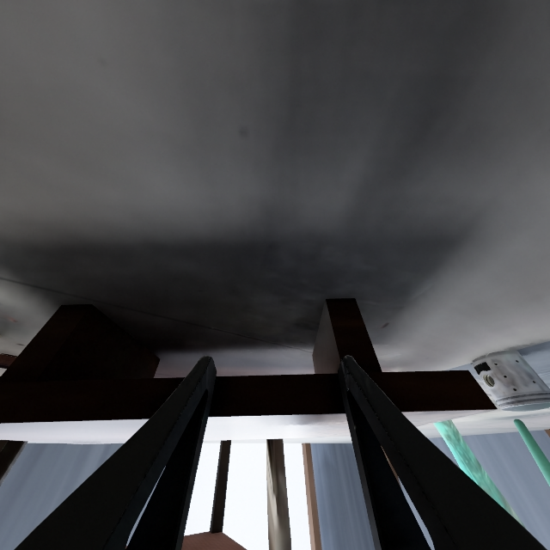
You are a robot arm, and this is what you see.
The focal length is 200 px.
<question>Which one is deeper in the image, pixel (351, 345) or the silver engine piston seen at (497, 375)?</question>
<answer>The silver engine piston seen at (497, 375)</answer>
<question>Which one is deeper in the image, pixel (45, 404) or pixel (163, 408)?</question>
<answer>Pixel (45, 404)</answer>
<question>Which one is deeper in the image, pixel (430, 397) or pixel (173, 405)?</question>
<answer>Pixel (430, 397)</answer>
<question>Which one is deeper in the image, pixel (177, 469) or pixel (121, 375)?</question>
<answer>Pixel (121, 375)</answer>
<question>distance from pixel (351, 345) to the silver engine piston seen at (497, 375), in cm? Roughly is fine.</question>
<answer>27 cm</answer>
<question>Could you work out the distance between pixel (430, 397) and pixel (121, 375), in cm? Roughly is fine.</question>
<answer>25 cm</answer>
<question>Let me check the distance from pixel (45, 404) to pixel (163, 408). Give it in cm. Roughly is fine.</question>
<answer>8 cm</answer>
